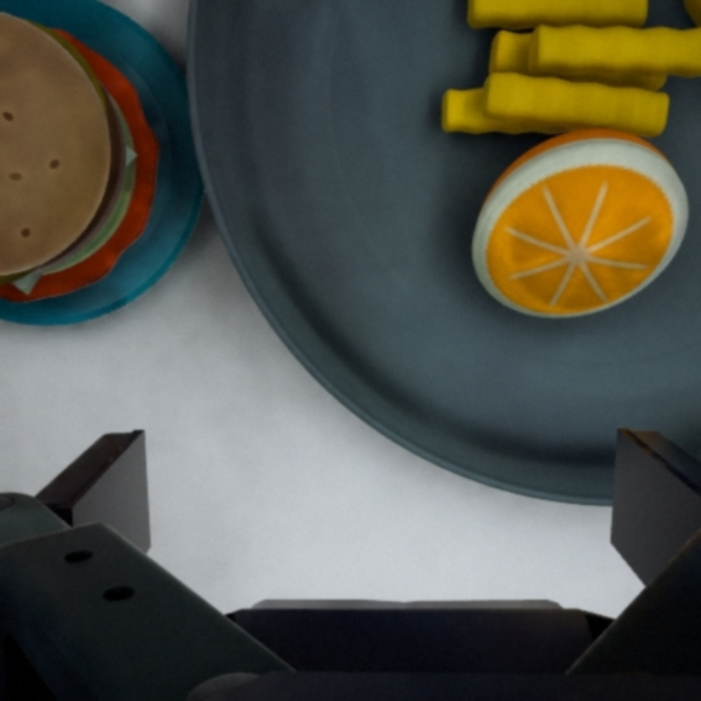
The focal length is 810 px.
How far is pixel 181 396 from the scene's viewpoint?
0.882 ft

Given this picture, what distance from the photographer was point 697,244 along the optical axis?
260 mm

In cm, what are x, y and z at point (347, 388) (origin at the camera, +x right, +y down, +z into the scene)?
(-0.1, 1.1, 23.4)

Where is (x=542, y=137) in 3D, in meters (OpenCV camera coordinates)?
(0.061, -0.067, 0.256)

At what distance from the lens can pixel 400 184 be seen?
256mm

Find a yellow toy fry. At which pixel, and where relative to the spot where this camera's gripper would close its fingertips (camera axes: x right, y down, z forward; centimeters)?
[608, 47], offset (6.7, -10.8, 7.7)

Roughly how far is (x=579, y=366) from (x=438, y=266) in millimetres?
56

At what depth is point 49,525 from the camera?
8.9 cm

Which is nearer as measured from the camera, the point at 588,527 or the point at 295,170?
the point at 295,170

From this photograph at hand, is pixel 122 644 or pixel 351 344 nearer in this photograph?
pixel 122 644

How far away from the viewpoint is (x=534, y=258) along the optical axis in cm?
22.6

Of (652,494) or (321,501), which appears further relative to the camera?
(321,501)

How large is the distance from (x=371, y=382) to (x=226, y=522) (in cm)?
7.1

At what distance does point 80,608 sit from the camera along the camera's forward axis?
6.2 cm

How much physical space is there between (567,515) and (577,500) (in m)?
0.04

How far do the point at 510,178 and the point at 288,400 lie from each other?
0.10m

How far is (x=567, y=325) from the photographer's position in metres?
0.26

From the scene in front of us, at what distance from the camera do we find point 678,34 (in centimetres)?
23.0
